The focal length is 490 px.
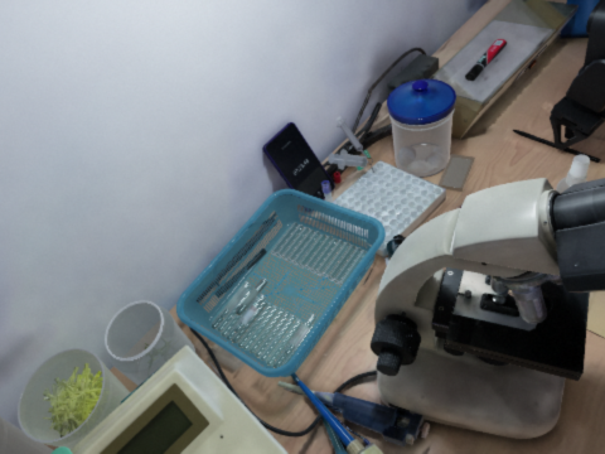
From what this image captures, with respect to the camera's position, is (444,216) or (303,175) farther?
(303,175)

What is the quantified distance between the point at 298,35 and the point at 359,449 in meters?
0.64

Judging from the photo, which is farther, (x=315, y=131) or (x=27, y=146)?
(x=315, y=131)

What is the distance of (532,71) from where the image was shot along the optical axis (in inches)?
42.08

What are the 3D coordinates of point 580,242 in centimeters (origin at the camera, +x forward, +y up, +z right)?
(39.5, -1.2, 21.4)

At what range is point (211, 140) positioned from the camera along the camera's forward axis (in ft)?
2.51

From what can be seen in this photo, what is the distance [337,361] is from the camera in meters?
0.72

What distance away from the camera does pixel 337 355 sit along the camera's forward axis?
0.73m

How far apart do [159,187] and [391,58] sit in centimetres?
60.7

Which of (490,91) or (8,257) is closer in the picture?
(8,257)

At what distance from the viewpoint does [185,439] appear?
55.8cm

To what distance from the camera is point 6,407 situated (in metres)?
0.67

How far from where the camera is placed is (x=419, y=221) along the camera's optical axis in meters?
0.85

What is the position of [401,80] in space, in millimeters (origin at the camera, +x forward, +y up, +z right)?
(1052, 311, 208)

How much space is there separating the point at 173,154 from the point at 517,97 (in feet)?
2.34

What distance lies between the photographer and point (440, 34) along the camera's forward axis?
1180 millimetres

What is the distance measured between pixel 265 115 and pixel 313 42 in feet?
0.51
